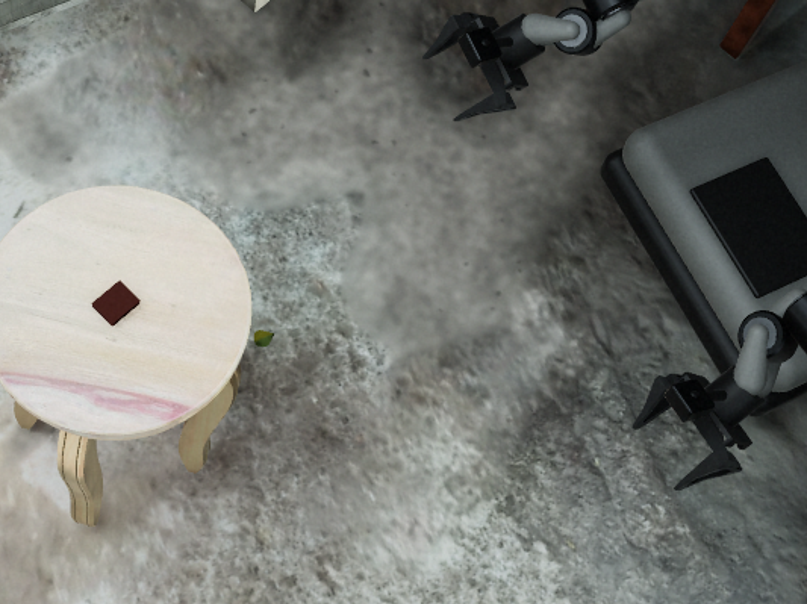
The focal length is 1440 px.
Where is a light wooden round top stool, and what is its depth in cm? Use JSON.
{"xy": [44, 368], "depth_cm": 165.1}
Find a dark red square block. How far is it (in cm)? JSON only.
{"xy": [120, 297], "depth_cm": 168.6}
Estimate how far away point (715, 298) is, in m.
2.211
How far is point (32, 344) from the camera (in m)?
1.660
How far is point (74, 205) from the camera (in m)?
1.735
